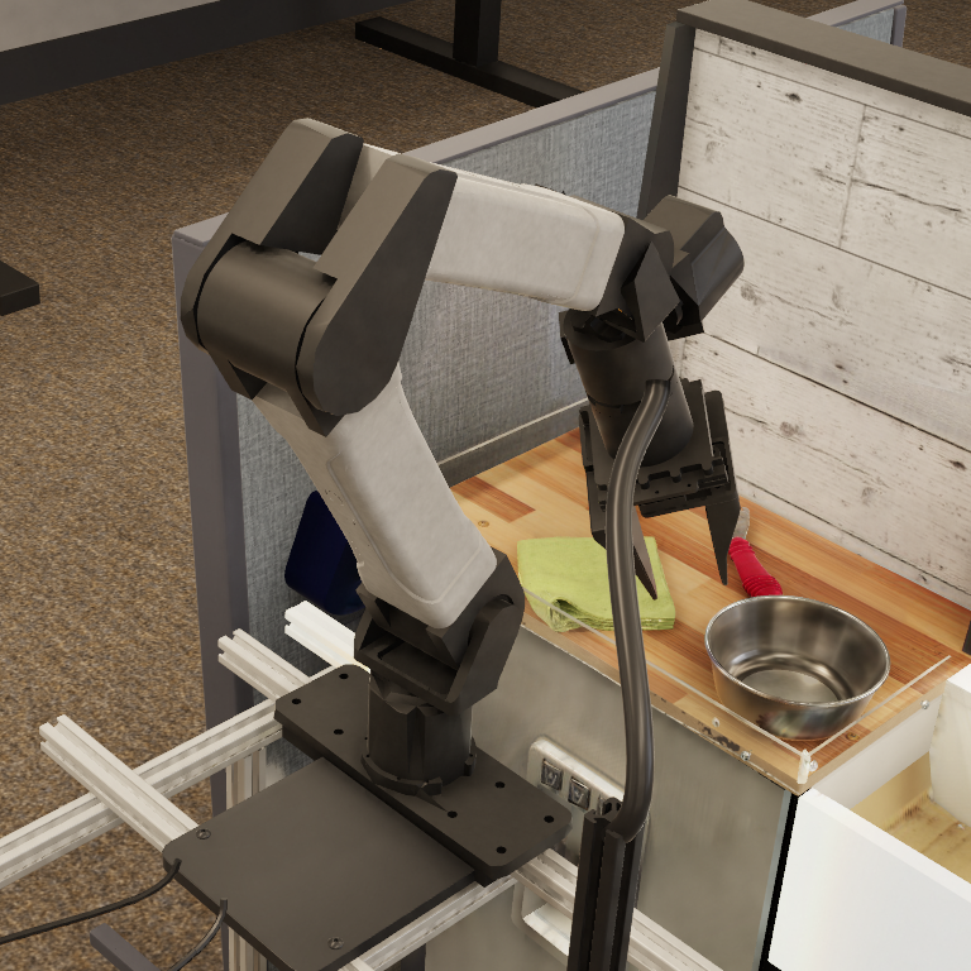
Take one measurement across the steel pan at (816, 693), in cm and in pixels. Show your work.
Real size ~ 11.6 cm
Edge pixels: (713, 615), (866, 707)
Size in the image = sqrt((866 - 713)**2 + (707 - 615)**2) = 179 px
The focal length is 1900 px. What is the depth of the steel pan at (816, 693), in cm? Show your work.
Distance = focal length * real size / size in the image = 1900 * 11.6 / 179 = 123.1 cm
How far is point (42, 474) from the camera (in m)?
2.475
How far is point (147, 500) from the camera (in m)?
2.431
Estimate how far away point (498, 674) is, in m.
1.101
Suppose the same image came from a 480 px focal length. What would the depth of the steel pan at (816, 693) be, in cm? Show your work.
Distance = focal length * real size / size in the image = 480 * 11.6 / 179 = 31.1 cm
